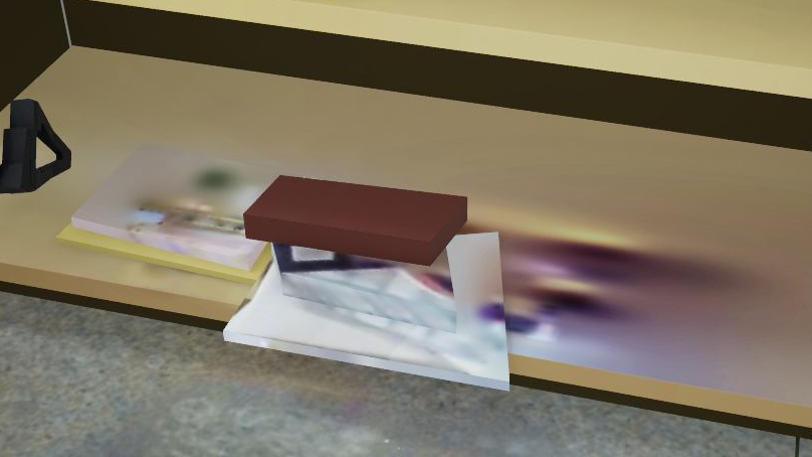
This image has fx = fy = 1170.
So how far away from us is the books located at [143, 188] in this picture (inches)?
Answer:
about 45.6 inches
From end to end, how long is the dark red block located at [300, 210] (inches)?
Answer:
about 7.4 inches
